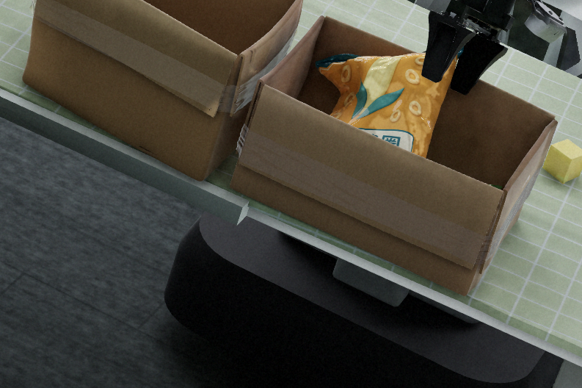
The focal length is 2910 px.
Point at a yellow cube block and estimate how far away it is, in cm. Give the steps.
Position in the image: (566, 161)
Endpoints: (553, 176), (576, 145)
Size in pixels = sqrt((576 - 553)**2 + (176 - 145)**2) = 39 px
Real size ~ 4.7 cm
Distance from the camera = focal length * real size / size in pixels = 2910 * 4.7 / 39 = 350.7 cm
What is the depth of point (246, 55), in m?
3.22
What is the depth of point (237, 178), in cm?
330.5
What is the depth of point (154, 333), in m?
4.34
